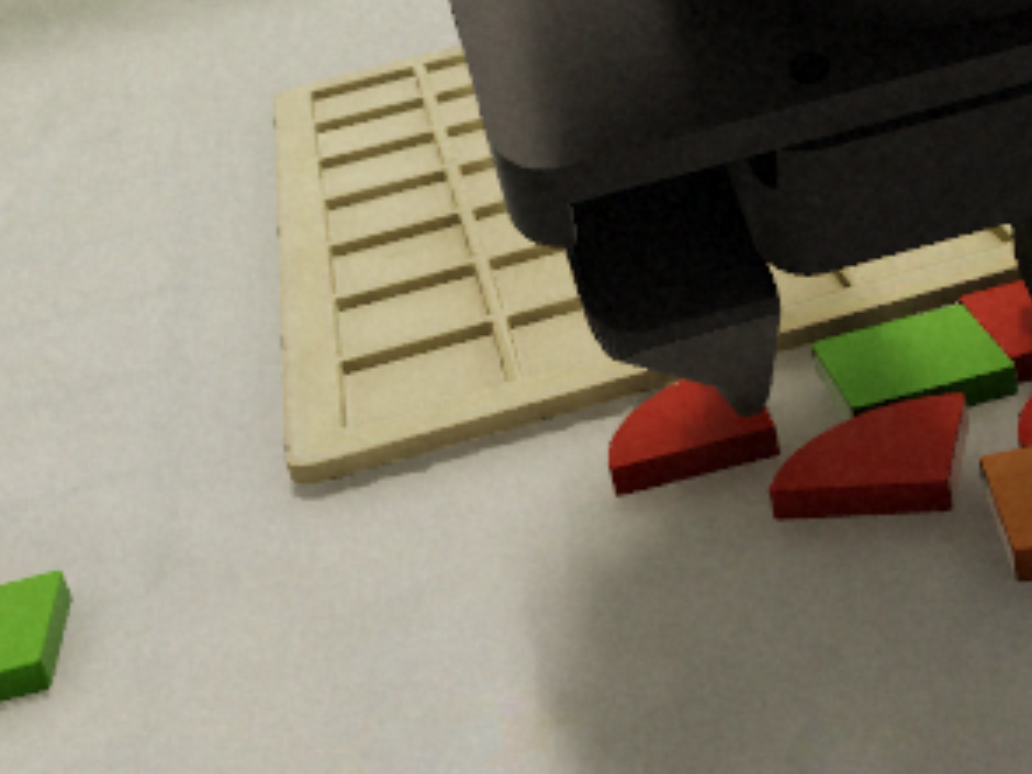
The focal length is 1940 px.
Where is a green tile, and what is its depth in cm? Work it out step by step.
Pixel: (970, 355)
Opposite edges: (829, 390), (997, 346)
Apparent span = sqrt((997 - 829)**2 + (390 - 346)**2) = 174 px
True span ~ 2.6 cm
Distance = focal length * true span / apparent span = 1940 * 2.6 / 174 = 29.0 cm
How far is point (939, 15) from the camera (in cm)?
18.5
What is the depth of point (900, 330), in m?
0.296
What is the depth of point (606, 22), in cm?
18.8
